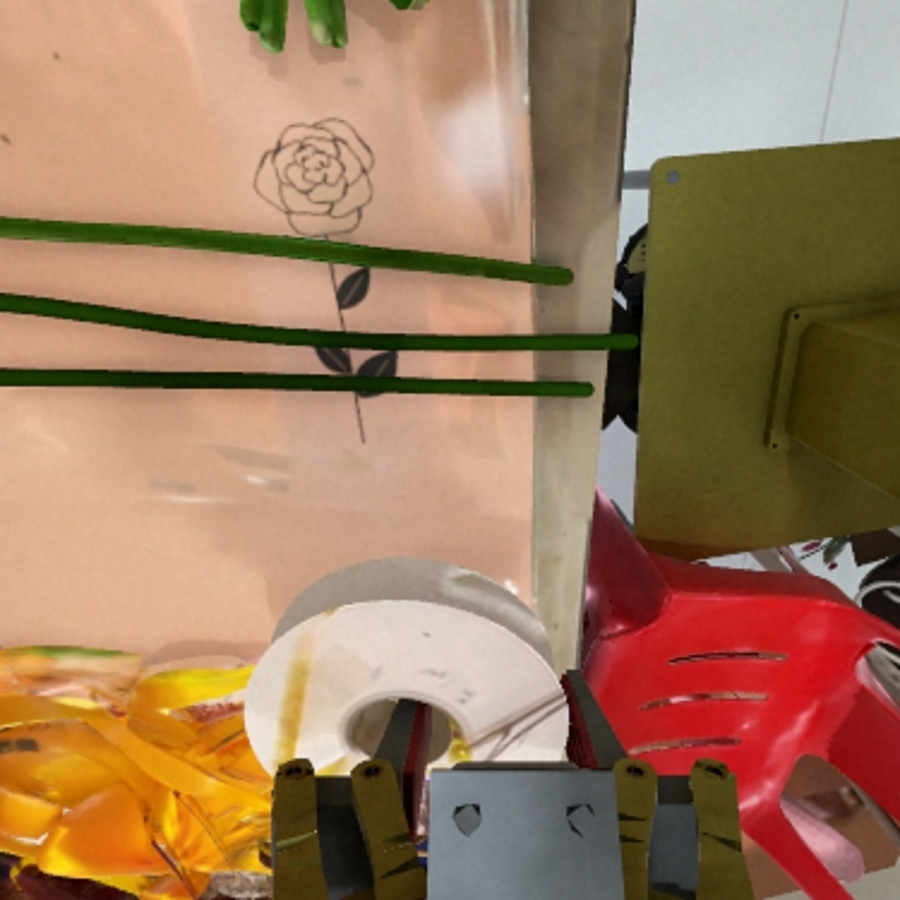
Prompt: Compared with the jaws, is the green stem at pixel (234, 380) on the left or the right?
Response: left

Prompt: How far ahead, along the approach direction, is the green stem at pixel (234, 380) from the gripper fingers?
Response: 23 mm

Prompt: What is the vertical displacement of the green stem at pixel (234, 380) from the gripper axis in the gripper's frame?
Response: 121 mm up

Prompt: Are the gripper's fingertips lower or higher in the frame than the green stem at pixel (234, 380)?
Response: lower

